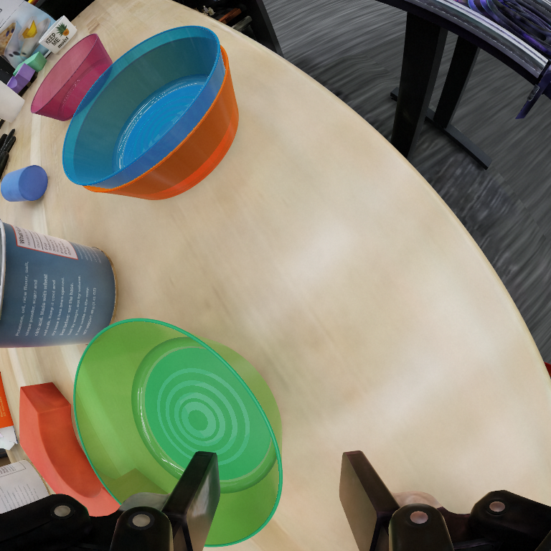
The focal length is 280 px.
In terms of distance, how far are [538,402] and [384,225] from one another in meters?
0.139

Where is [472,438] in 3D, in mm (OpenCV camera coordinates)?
(105, 87, 105)

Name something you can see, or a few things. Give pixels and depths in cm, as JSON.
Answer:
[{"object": "orange bowl", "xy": [194, 169], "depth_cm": 14.2}, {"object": "blue cylinder block", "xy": [26, 184], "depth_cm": 19.8}, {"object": "purple block", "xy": [24, 81], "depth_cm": 32.0}]

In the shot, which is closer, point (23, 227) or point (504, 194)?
point (23, 227)

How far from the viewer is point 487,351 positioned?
0.110 metres

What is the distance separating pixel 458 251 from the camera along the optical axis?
0.397ft

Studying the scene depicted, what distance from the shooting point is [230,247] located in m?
0.153

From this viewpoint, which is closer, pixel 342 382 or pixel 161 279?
pixel 342 382

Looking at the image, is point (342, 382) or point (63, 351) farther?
point (63, 351)

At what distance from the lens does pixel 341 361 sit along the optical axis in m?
0.130

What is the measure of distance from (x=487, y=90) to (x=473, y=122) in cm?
33.0

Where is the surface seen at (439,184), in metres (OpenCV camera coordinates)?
(0.701, -0.388, 1.011)

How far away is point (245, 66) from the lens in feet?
0.563

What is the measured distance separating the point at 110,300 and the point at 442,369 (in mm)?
201

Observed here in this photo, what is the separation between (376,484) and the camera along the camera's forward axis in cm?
5.7

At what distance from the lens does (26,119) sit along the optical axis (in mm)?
299

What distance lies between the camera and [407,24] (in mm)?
359

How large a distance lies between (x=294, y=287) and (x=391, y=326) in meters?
0.052
